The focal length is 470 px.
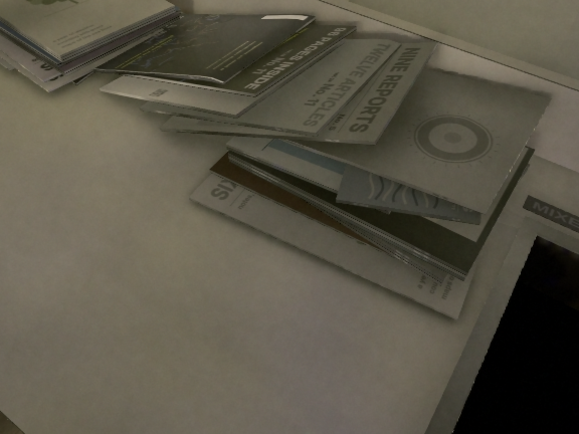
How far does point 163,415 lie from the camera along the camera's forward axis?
1.277 ft

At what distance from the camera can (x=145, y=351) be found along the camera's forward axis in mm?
424

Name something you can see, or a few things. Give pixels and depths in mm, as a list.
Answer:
- dark magazine [230,54]: 595 mm
- booklet [387,191]: 463 mm

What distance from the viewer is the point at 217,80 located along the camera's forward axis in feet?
1.79

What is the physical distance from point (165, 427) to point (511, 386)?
2.241 ft

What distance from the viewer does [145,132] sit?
0.61 metres

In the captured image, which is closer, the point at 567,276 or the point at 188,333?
the point at 188,333

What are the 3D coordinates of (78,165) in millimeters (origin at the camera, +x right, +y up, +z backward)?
(-251, 62, -571)

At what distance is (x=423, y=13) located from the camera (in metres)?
0.59

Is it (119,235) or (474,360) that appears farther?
(119,235)

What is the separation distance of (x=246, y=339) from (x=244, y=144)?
0.22 m

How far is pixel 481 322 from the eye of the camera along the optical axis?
44.8cm

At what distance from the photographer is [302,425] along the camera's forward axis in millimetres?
386

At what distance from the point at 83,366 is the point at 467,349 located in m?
0.34

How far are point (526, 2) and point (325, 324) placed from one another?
416 mm

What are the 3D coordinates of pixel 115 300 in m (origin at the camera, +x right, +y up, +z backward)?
(-0.166, -0.080, -0.456)

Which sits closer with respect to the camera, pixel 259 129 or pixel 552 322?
pixel 259 129

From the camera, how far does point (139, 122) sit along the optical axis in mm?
625
